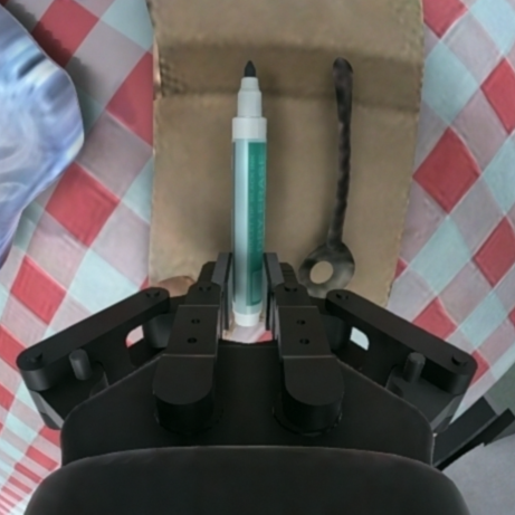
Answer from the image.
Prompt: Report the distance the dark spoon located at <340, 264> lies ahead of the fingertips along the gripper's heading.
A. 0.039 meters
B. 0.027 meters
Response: B

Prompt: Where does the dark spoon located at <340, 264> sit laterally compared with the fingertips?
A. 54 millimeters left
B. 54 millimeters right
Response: B

